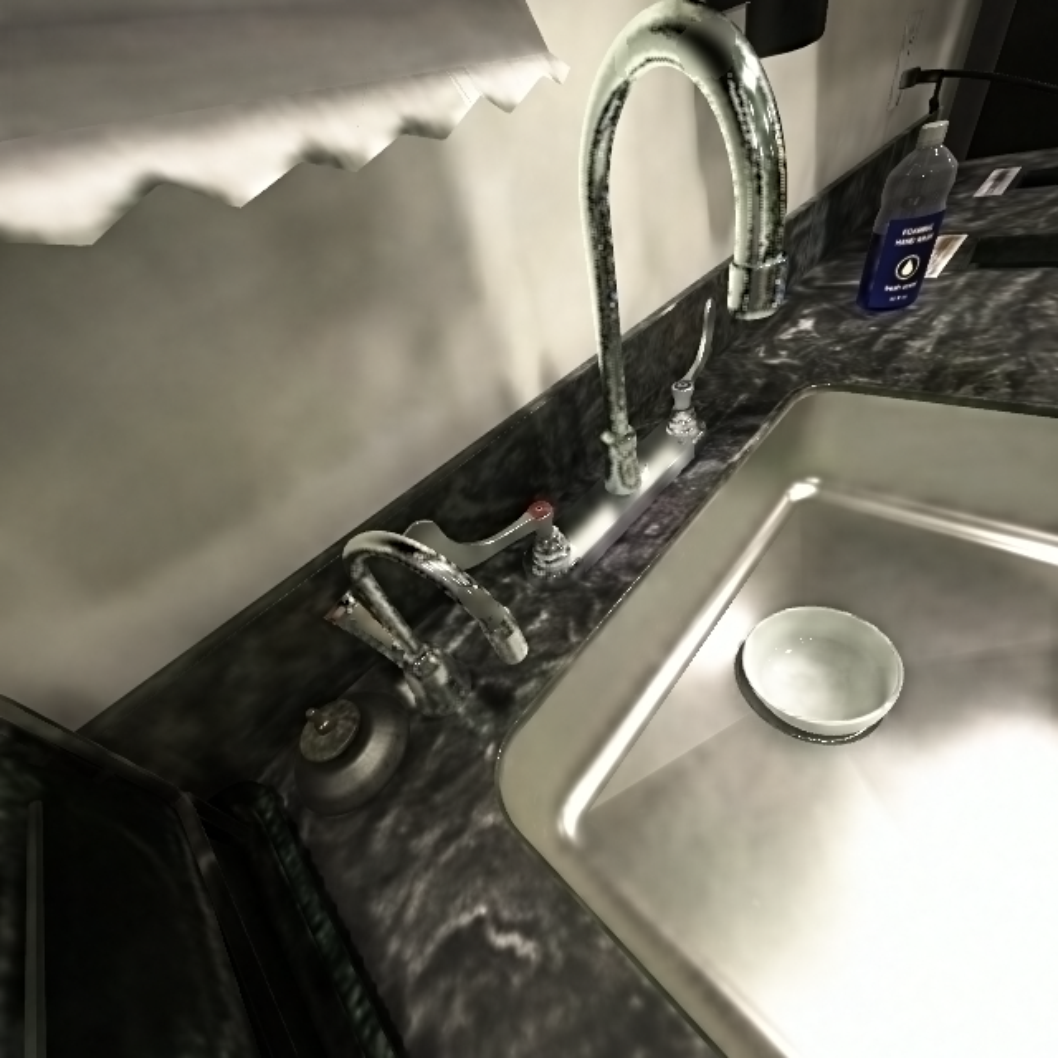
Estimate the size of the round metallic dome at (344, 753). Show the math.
True size ≈ 6.9 cm
Edges: (296, 753), (405, 753)
Size in the image = 405 - 296 = 109 px
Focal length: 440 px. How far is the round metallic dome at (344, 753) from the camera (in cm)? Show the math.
Depth = focal length · true size / size in the image = 440 · 6.9 / 109 = 27.9 cm
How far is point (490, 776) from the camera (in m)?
0.267
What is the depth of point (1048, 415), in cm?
38.6
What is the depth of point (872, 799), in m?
0.334
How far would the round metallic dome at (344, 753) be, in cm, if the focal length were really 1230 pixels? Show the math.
Depth = focal length · true size / size in the image = 1230 · 6.9 / 109 = 77.9 cm
